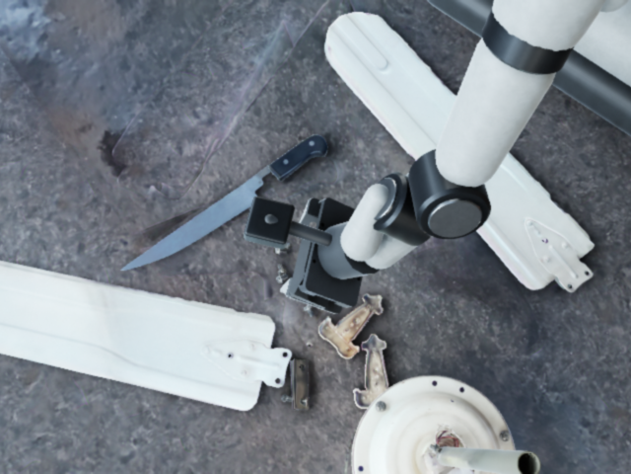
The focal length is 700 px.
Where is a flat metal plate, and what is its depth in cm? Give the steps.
Position in the image: (303, 394)
Edge pixels: (294, 359), (294, 410)
Size in the image = 410 - 359 = 51 px
Real size ≈ 6.2 cm
Distance = focal length * real size / size in the image = 700 * 6.2 / 51 = 85.1 cm
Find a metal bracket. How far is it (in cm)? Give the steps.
Position in the image: (345, 330)
Edge pixels: (332, 344), (380, 296)
Size in the image = sqrt((380 - 332)^2 + (344 - 296)^2) = 68 px
Real size ≈ 8.9 cm
Distance = focal length * real size / size in the image = 700 * 8.9 / 68 = 91.6 cm
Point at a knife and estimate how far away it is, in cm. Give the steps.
Position in the image: (214, 213)
Edge pixels: (140, 266), (325, 140)
Size in the image = sqrt((325 - 140)^2 + (266 - 140)^2) = 224 px
Real size ≈ 29.6 cm
Distance = focal length * real size / size in the image = 700 * 29.6 / 224 = 92.5 cm
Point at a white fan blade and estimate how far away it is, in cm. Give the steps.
Position in the image: (183, 340)
Edge pixels: (117, 381), (136, 289)
Size in the image = sqrt((136 - 117)^2 + (381 - 289)^2) = 94 px
Real size ≈ 11.6 cm
Distance = focal length * real size / size in the image = 700 * 11.6 / 94 = 86.4 cm
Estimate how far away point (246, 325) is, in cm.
88.8
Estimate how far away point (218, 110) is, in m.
0.984
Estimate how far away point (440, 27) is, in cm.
105.3
